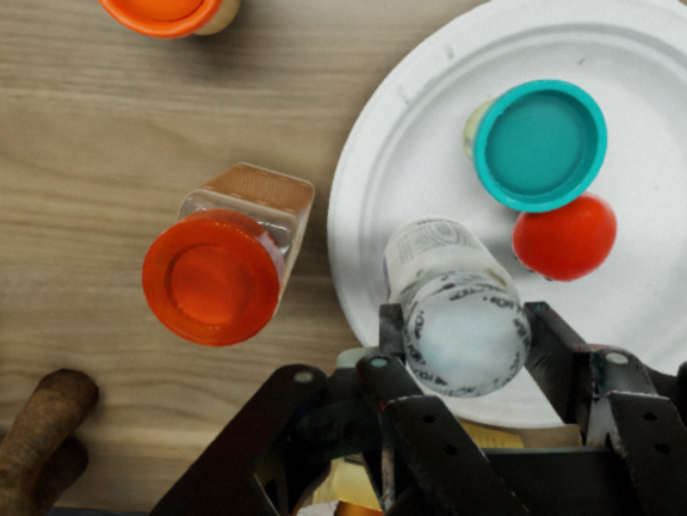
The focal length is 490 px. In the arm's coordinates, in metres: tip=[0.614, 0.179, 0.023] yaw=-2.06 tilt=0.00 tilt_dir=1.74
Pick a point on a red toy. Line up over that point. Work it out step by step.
Red toy: at (539, 241)
Where the gripper would land: (431, 263)
Offset right in the image ≈ 0.047 m
Offset up in the image ≈ 0.011 m
Image right, in the arm's axes = (cos(yaw), sin(yaw)) = (cos(-2.06), sin(-2.06)) = (-0.470, -0.883)
Image up, in the arm's axes = (-sin(yaw), cos(yaw)) = (0.883, -0.470)
Move = offset right × image right + offset up × image up = 0.047 × (-0.470, -0.883) + 0.011 × (0.883, -0.470) = (-0.012, -0.047) m
Target = tip + move = (0.614, 0.179) + (-0.012, -0.047) = (0.602, 0.132) m
Distance to move = √((-0.012)² + (-0.047)²) = 0.049 m
Lined up before the move (within 0.02 m)? 0.049 ≥ 0.02, so no
